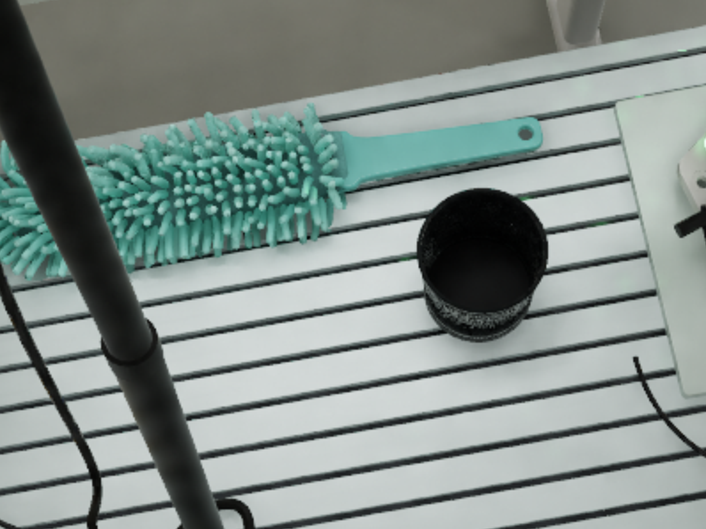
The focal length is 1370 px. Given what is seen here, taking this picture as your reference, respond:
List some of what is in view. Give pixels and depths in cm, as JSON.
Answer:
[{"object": "teal duster", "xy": [220, 199], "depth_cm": 97.1}, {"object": "bin", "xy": [490, 236], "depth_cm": 98.5}]

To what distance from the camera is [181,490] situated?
77.2 cm

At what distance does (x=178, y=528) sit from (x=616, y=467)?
0.309 m

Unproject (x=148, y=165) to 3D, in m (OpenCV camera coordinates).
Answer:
(-0.151, -0.072, 1.009)

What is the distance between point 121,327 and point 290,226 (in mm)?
437

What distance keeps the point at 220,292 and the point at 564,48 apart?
2.976 feet

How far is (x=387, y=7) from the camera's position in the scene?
1855mm

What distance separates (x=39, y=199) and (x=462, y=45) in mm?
1410

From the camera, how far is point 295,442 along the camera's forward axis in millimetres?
972

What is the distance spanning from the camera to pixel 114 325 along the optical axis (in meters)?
0.571

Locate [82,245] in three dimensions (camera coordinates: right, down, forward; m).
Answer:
(-0.100, -0.007, 0.503)

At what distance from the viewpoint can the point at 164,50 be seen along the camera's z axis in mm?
1856

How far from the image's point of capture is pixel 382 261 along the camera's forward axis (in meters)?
1.008

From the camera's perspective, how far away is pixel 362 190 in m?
1.025

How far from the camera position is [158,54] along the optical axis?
1.855m
